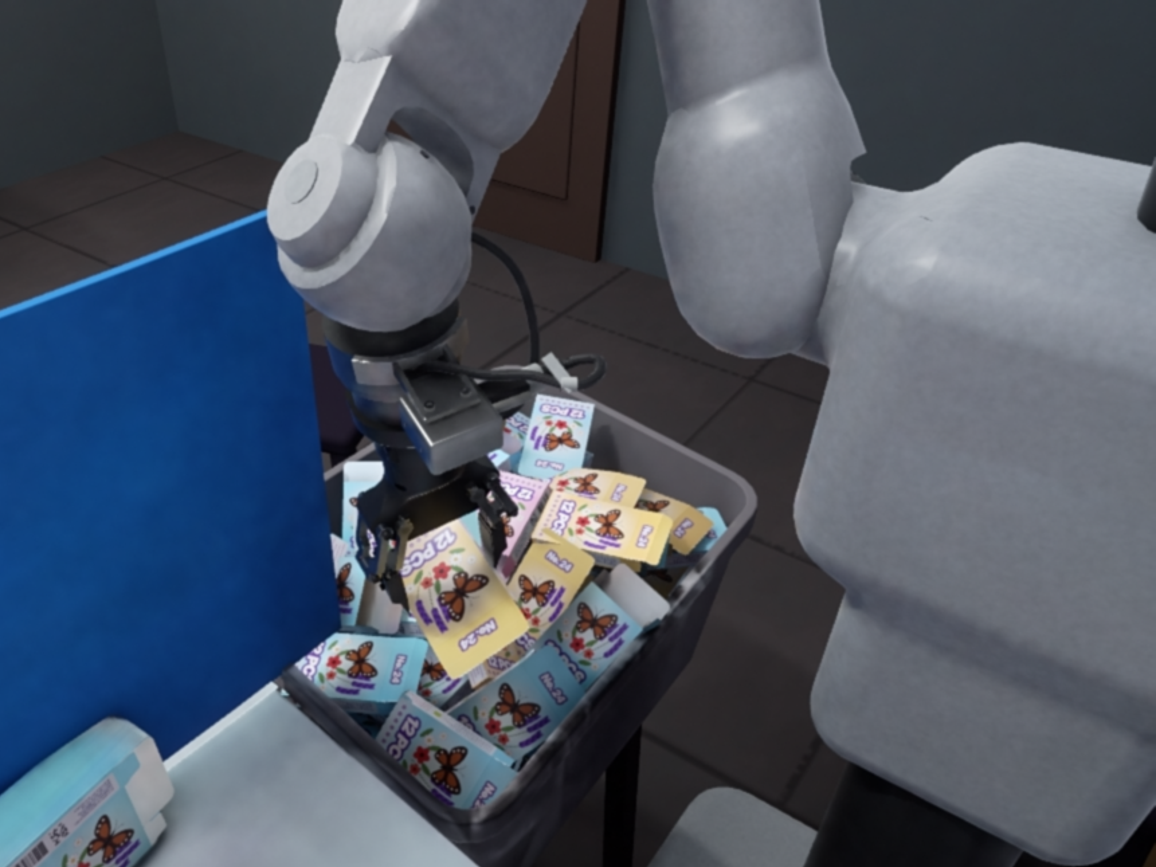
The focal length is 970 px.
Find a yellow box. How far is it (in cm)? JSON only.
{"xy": [619, 541], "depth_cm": 89.7}
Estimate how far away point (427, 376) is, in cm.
49.5
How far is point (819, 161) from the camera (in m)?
0.503
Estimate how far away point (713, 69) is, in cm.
51.5
